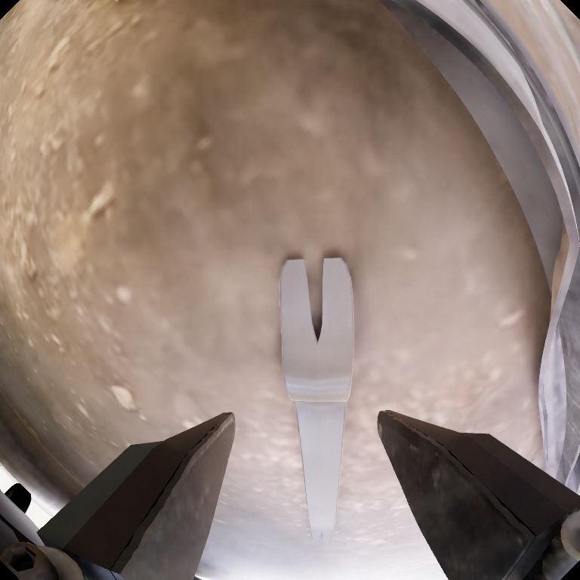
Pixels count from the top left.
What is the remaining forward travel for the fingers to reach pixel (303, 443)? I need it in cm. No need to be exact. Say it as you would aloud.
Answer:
five centimetres
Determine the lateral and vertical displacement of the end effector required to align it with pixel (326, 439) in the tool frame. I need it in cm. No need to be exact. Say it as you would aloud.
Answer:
one centimetre to the right, three centimetres down
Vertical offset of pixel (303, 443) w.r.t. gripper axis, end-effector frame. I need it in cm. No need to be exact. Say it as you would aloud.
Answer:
four centimetres down
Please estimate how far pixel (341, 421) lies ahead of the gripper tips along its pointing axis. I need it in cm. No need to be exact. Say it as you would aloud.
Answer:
four centimetres
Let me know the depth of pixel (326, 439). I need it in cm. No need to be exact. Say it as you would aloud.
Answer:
twelve centimetres
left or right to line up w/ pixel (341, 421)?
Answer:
right
